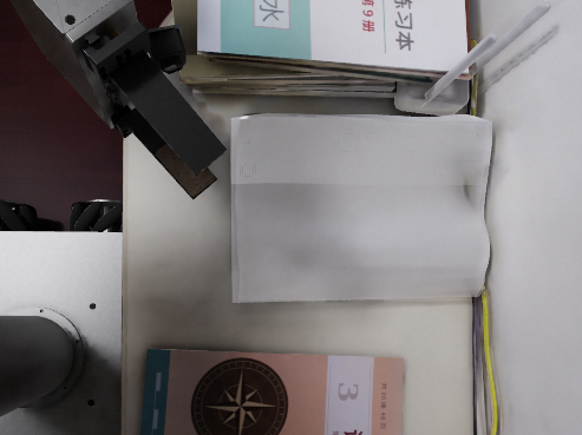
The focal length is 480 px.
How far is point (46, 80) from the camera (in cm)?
125.4
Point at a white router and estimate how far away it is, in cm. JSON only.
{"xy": [435, 98], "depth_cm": 57.8}
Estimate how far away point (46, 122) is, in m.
1.244
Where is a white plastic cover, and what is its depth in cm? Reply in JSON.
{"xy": [393, 231], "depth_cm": 57.5}
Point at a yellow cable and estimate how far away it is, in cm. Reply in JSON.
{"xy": [492, 393], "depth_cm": 57.7}
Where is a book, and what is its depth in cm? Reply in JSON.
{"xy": [341, 78], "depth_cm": 56.6}
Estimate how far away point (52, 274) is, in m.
0.941
